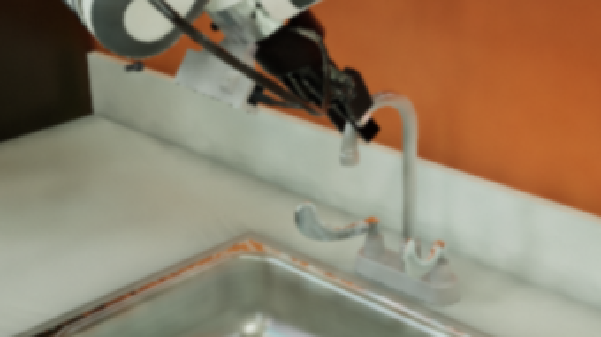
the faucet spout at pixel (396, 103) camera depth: 4.0 feet.
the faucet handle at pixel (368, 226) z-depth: 4.3 feet.
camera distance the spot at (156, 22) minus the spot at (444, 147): -1.1 feet.
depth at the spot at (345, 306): 4.3 feet.
